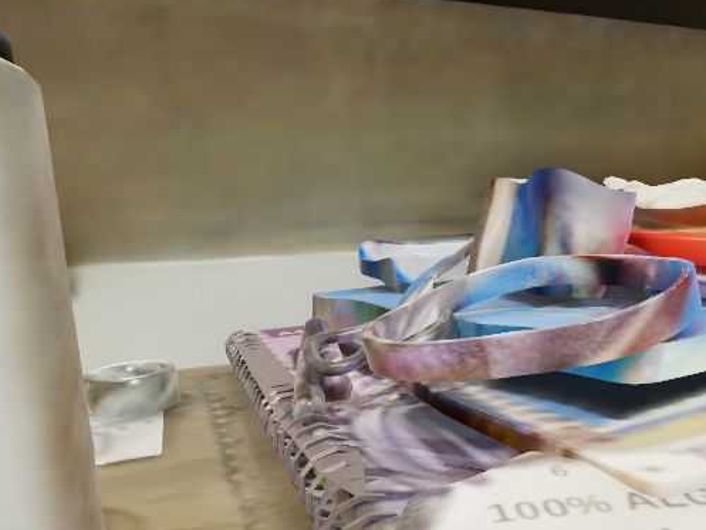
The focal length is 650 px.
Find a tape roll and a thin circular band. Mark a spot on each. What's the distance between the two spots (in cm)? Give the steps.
Tape roll: at (114, 385), depth ≈ 25.8 cm
Thin circular band: at (516, 360), depth ≈ 12.3 cm
Difference in the image plane ≈ 14.6 cm
Depth difference = 25.8 − 12.3 = 13.5 cm
Distance = √(difference in the image plane² + depth difference²) = √(14.6² + 13.5²) = 19.9 cm
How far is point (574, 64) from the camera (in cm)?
71.1
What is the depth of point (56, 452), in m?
0.07
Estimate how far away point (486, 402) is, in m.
0.17
